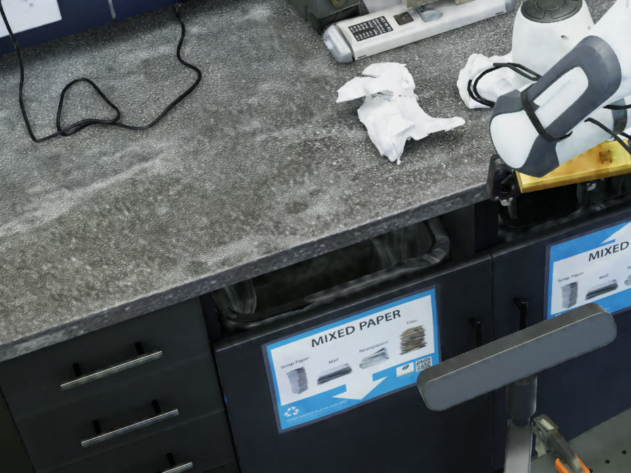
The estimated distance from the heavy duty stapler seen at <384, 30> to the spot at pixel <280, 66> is 0.18 m.
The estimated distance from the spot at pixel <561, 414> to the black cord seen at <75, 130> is 1.03 m.
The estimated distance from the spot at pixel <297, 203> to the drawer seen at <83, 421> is 0.46 m.
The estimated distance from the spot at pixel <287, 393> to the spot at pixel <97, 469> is 0.32 m.
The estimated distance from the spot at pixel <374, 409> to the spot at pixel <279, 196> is 0.47 m.
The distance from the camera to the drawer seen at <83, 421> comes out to 2.12 m.
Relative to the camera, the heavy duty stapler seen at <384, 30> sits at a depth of 2.28 m.
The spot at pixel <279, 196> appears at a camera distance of 2.08 m.
